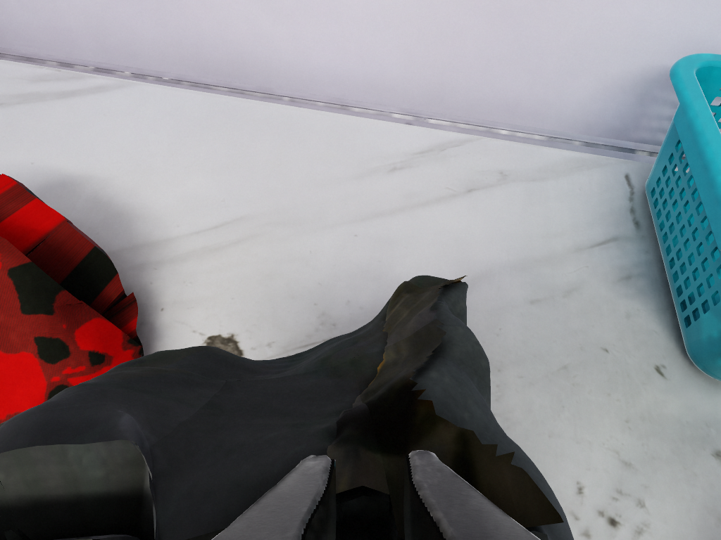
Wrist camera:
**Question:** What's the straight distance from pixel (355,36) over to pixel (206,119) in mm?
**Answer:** 171 mm.

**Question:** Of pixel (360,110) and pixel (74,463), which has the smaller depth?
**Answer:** Pixel (74,463).

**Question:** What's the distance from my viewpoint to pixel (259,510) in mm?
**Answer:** 44 mm.

